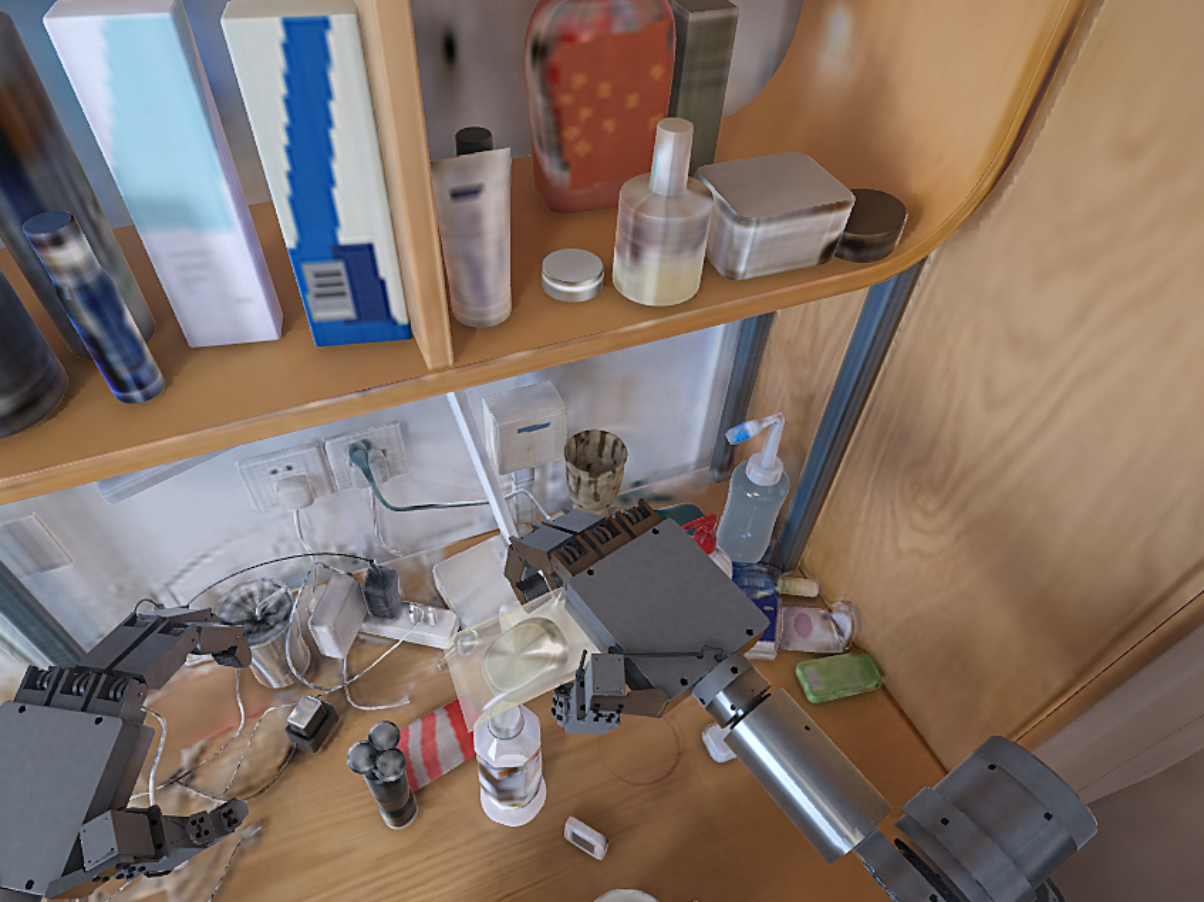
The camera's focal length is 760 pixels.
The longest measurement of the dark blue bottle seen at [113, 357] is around 11.0 cm.
